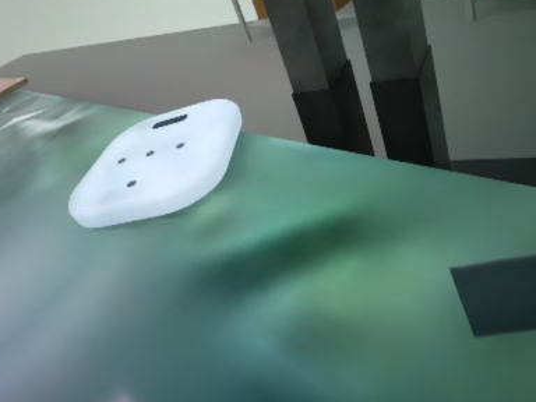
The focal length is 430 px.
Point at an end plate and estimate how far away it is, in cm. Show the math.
Pixel: (162, 152)
Endpoints: (69, 195), (235, 140)
Size in pixels = √((235 − 69)² + (195 − 140)²) = 175 px
Physical size ≈ 3.4 cm
Distance from the camera = focal length × physical size / size in pixels = 430 × 3.4 / 175 = 8.4 cm
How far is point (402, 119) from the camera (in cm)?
47.7
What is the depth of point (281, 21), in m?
0.477
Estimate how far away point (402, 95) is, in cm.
46.0
